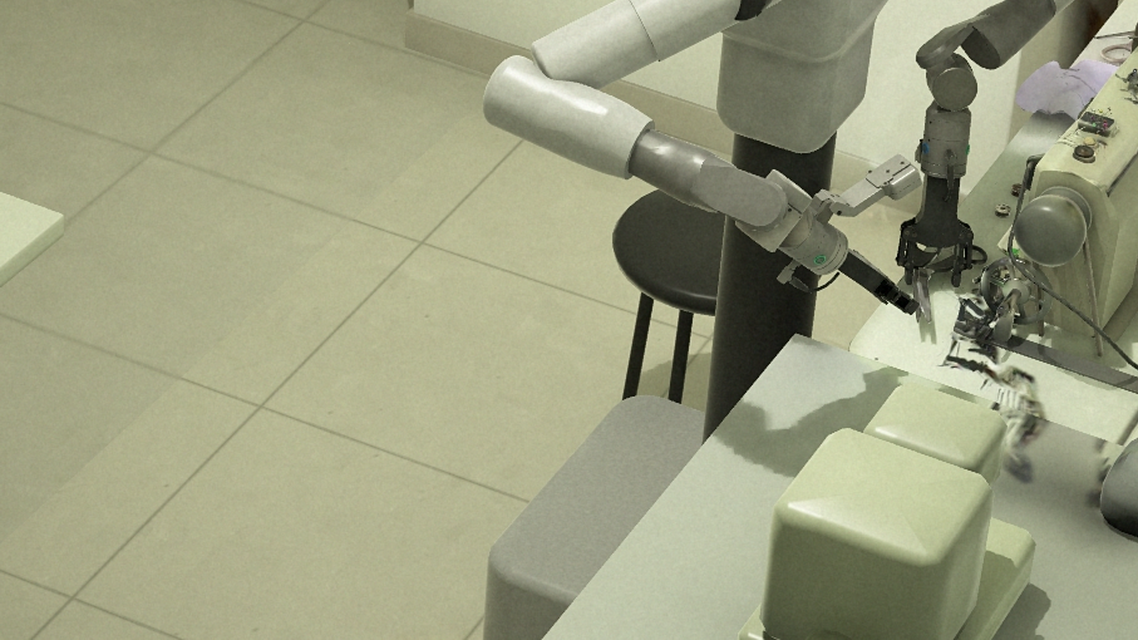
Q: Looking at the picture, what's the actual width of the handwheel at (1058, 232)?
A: 0.10 m.
